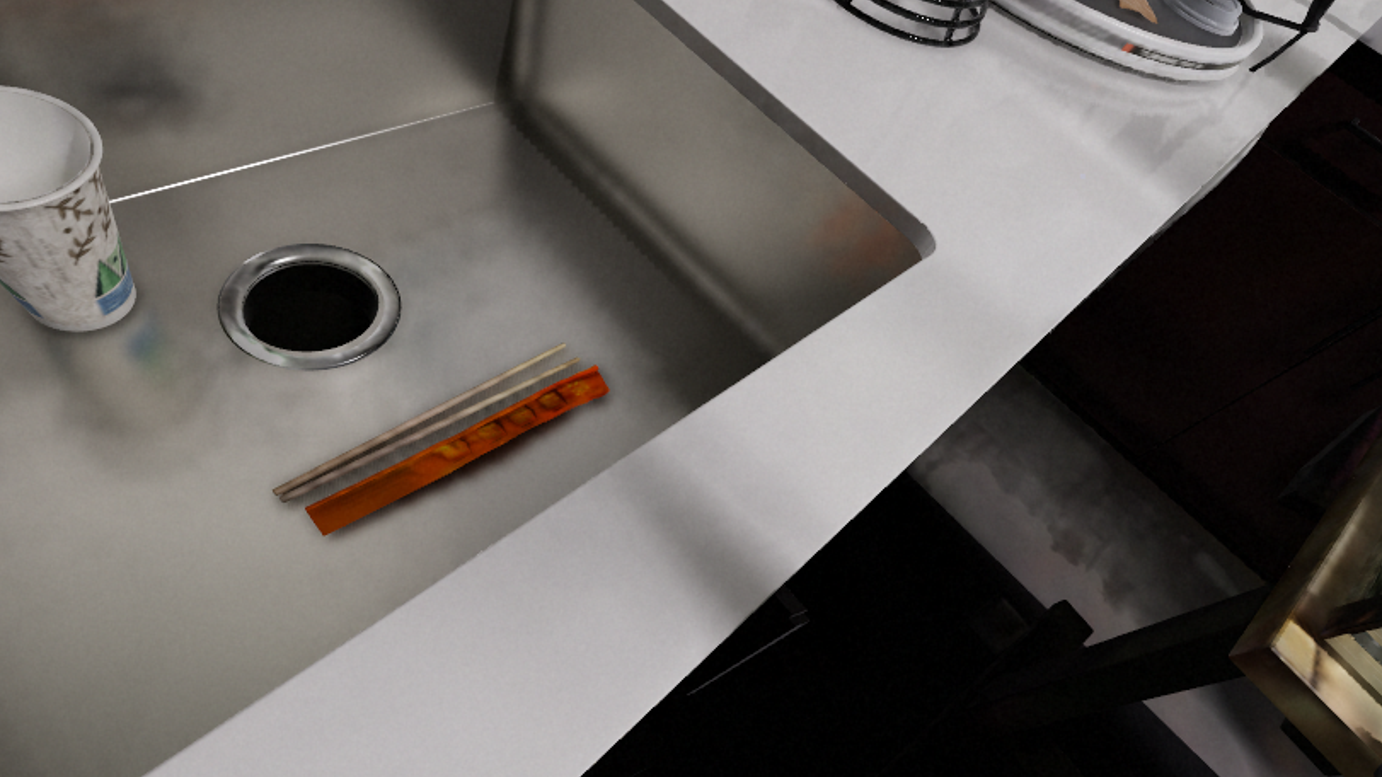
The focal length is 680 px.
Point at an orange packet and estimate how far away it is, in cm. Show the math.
Location: (530, 414)
Opposite edges: (313, 522), (601, 378)
Size in the image = √((601 - 313)² + (522 - 378)²) = 322 px
Physical size ≈ 21.3 cm
Distance = focal length · physical size / size in the image = 680 · 21.3 / 322 = 45.0 cm
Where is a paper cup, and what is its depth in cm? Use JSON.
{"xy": [16, 186], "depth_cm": 39.2}
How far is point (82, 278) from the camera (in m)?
0.388
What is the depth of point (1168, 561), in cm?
155.9
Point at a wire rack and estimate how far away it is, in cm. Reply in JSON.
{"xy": [955, 21], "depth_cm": 54.3}
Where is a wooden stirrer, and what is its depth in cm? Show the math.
Location: (423, 431)
Opposite edges: (281, 500), (579, 359)
Size in the image = √((579 - 281)² + (500 - 359)²) = 330 px
Physical size ≈ 22.0 cm
Distance = focal length · physical size / size in the image = 680 · 22.0 / 330 = 45.3 cm
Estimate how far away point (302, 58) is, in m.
0.485
